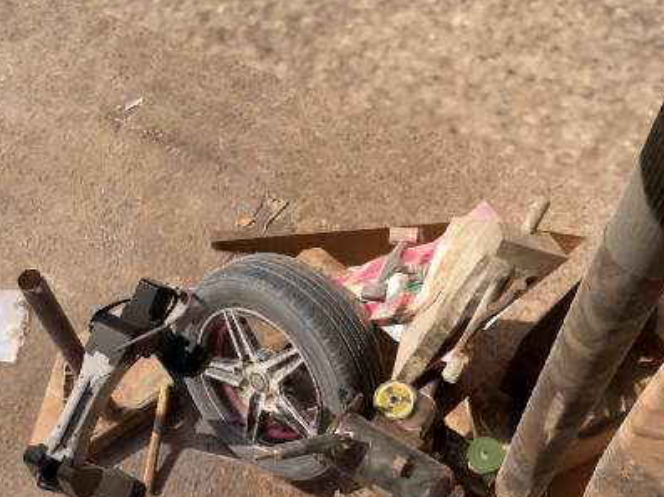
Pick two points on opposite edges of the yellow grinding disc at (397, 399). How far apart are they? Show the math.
True size ≈ 8.3 cm
Edge pixels: (373, 399), (416, 399)
Size in the image = 416 - 373 = 43 px
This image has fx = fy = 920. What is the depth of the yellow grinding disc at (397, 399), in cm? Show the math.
Depth = focal length × true size / size in the image = 920 × 8.3 / 43 = 177.6 cm
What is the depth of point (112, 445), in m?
2.317
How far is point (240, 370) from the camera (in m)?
2.100
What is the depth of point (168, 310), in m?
1.590
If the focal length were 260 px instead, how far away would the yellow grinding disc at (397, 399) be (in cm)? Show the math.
Depth = focal length × true size / size in the image = 260 × 8.3 / 43 = 50.2 cm
